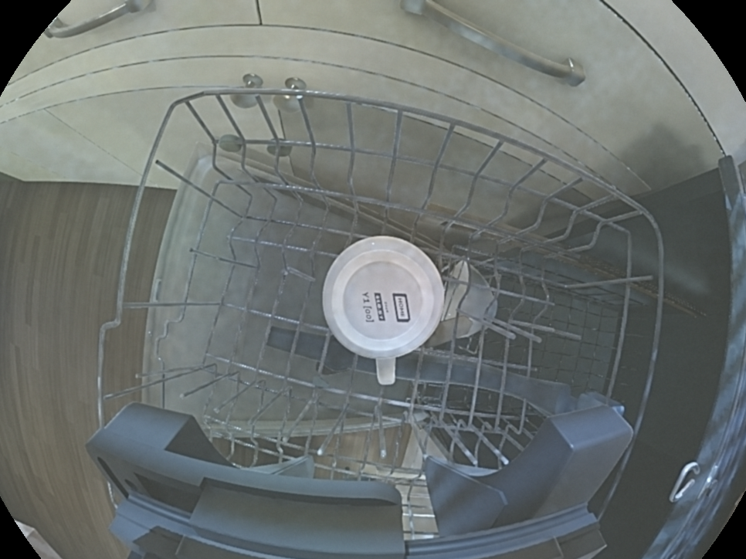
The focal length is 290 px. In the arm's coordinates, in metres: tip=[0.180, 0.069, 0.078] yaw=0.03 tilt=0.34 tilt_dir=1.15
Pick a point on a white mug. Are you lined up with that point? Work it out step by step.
White mug: pixel (361, 309)
Where the gripper would land: (348, 388)
Error right in the image ≈ 0.002 m
Error up in the image ≈ 0.082 m
Image right, in the arm's axes = (cos(yaw), sin(yaw)) = (cos(0.03), sin(0.03)) = (1.000, 0.030)
Image up, in the arm's axes = (-sin(yaw), cos(yaw)) = (-0.030, 1.000)
Move = error right × image right + error up × image up = 0.002 × (1.000, 0.030) + 0.082 × (-0.030, 1.000) = (0.000, 0.082) m
New position = tip + move = (0.180, 0.069) + (0.000, 0.082) = (0.180, 0.151) m
Distance to move = √(0.000² + 0.082²) = 0.082 m
Lined up (within 0.02 m)? 0.082 ≥ 0.02, so no
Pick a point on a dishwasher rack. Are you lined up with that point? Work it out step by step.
Dishwasher rack: pixel (561, 400)
Where the gripper would land: (348, 388)
Error right in the image ≈ 0.204 m
Error up in the image ≈ -0.012 m
Image right, in the arm's axes = (cos(yaw), sin(yaw)) = (cos(0.03), sin(0.03)) = (1.000, 0.030)
Image up, in the arm's axes = (-sin(yaw), cos(yaw)) = (-0.030, 1.000)
Move = error right × image right + error up × image up = 0.204 × (1.000, 0.030) + (-0.012) × (-0.030, 1.000) = (0.204, -0.006) m
New position = tip + move = (0.180, 0.069) + (0.204, -0.006) = (0.384, 0.063) m
Distance to move = √(0.204² + (-0.006)²) = 0.204 m
Lined up (within 0.02 m)? 0.204 ≥ 0.02, so no
